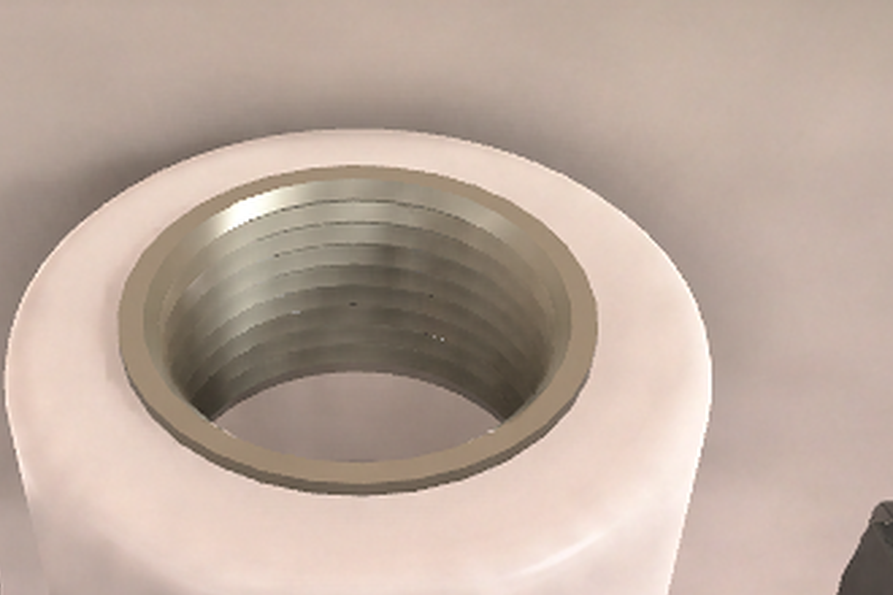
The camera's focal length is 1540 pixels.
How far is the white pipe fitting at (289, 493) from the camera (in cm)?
8.3
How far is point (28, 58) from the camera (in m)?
0.10
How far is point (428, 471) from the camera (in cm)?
8.1
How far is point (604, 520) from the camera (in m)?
0.08
